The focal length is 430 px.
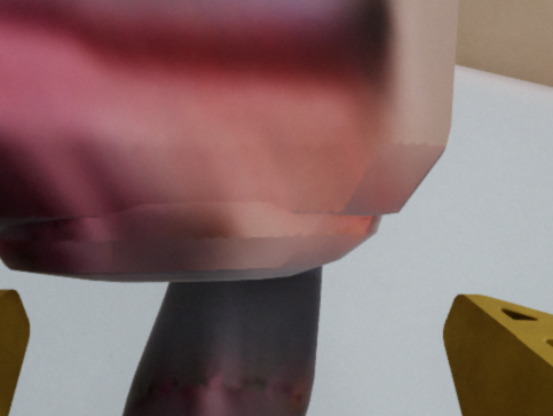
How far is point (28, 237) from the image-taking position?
0.215ft

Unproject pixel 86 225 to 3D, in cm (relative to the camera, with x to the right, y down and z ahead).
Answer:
(-2.9, 0.3, 6.4)

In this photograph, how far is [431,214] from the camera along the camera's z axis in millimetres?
154

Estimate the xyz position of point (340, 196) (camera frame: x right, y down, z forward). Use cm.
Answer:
(1.0, -0.2, 6.8)

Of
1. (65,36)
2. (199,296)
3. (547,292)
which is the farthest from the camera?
(547,292)

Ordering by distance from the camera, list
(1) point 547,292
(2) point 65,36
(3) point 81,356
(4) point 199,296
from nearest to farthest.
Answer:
(2) point 65,36 → (4) point 199,296 → (3) point 81,356 → (1) point 547,292

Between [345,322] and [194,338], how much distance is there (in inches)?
2.75

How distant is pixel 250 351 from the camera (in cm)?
9.2

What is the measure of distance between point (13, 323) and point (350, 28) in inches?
3.42

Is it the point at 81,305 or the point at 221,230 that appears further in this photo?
the point at 81,305

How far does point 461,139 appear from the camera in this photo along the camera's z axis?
0.16m

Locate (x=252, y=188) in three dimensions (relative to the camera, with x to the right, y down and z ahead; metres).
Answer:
(-0.004, -0.003, 0.065)

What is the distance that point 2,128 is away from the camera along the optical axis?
0.186ft

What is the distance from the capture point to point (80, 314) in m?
0.14

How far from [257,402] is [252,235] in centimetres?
4.4

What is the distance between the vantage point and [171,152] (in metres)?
0.06

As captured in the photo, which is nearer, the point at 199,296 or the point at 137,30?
the point at 137,30

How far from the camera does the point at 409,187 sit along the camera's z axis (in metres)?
0.07

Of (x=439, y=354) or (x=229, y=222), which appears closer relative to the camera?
(x=229, y=222)

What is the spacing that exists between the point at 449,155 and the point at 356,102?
4.10 inches

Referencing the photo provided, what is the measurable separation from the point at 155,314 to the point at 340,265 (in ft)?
0.21

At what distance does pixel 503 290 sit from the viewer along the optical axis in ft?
0.51
